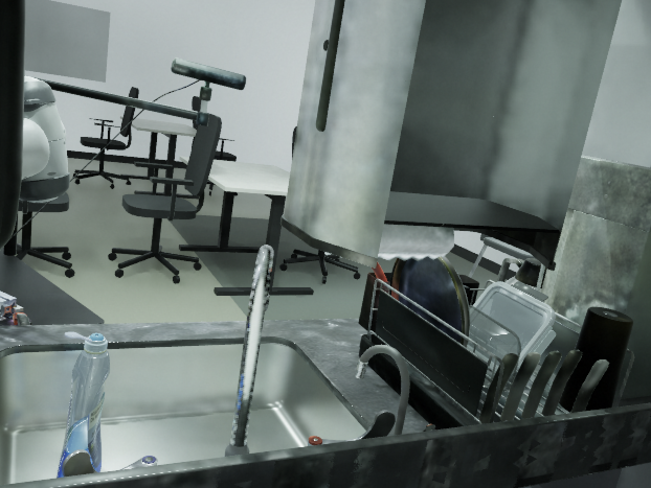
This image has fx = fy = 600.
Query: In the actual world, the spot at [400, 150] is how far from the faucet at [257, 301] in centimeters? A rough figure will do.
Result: 31 centimeters.
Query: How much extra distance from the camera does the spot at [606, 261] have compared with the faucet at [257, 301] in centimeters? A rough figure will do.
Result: 49 centimeters.
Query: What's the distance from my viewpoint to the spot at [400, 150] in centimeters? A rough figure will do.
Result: 83 centimeters.
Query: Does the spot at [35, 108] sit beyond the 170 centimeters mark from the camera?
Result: No.
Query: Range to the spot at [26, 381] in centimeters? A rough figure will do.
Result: 104 centimeters.
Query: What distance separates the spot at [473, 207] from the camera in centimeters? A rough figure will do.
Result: 81 centimeters.
